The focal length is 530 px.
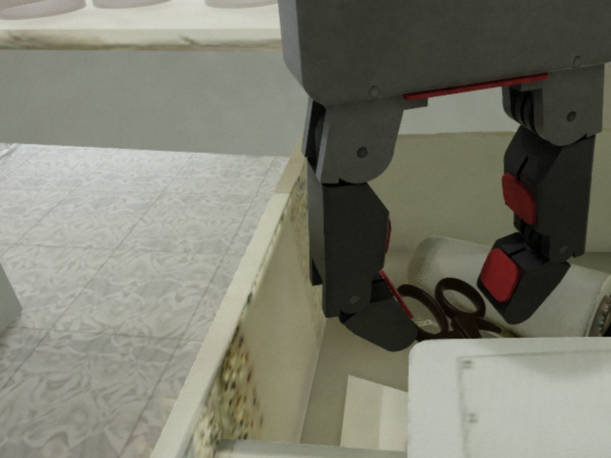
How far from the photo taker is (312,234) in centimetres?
31.9

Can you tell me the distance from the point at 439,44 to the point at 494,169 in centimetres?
29.2

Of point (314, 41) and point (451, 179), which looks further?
point (451, 179)

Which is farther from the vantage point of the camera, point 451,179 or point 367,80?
point 451,179

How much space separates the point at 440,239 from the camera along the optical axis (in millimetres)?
486

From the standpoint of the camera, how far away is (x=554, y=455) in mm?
174

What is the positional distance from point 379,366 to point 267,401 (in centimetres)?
13.8

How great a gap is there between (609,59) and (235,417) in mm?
270

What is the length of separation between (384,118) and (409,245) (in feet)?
1.096

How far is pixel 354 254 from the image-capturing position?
297mm

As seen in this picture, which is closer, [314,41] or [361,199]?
[314,41]

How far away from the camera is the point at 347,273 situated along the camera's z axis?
303 millimetres

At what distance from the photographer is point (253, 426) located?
0.309 metres

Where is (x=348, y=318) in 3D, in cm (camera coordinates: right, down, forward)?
(2.7, 5.5, 32.4)

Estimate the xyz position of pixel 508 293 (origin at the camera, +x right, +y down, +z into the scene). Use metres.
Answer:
(0.137, 0.043, 0.352)

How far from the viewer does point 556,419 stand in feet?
0.606

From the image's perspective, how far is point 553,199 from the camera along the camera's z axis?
0.312 m
